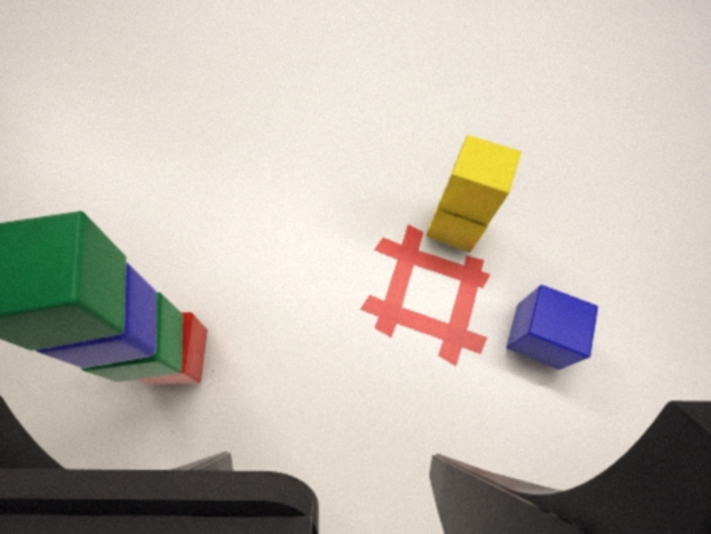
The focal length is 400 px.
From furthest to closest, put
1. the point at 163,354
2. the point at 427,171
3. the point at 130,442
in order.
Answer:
the point at 427,171
the point at 130,442
the point at 163,354

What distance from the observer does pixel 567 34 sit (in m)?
0.588

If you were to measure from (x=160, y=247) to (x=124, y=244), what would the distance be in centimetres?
3.8

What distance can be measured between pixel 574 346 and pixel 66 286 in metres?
0.349

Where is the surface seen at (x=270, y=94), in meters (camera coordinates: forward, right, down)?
(0.505, -0.110, -0.221)

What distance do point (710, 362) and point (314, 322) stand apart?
0.369 m

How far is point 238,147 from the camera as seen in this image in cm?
46.4

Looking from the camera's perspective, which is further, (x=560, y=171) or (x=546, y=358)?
(x=560, y=171)

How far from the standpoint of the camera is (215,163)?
1.483 ft

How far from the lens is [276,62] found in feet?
1.742

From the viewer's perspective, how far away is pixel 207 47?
0.537 meters

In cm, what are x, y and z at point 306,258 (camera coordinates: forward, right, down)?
(40.6, -5.1, -0.9)

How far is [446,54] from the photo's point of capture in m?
0.555

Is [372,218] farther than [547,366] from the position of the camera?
Yes

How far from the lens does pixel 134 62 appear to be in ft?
1.696

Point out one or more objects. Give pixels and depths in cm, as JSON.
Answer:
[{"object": "yellow block", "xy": [487, 164], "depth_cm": 34.5}, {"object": "red block", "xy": [195, 371], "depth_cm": 32.9}, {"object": "blue block", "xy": [562, 321], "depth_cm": 34.1}, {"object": "green block", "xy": [32, 258], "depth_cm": 17.5}]

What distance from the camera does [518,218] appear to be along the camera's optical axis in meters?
0.443

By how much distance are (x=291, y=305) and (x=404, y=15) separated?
473mm
